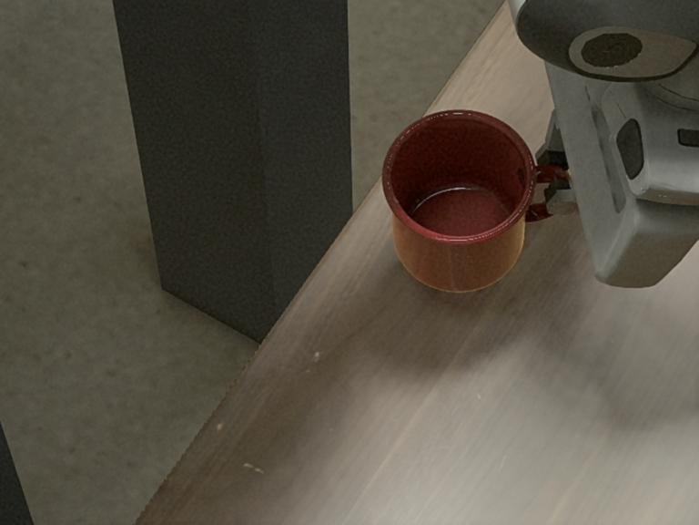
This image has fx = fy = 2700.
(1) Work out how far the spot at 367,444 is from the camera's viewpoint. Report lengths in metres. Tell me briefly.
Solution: Roughly 1.69m from the viewpoint.
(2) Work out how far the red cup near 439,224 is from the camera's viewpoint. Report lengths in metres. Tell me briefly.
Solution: Roughly 1.70m from the viewpoint.
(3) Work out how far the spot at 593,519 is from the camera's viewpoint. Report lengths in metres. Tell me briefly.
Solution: Roughly 1.66m from the viewpoint.
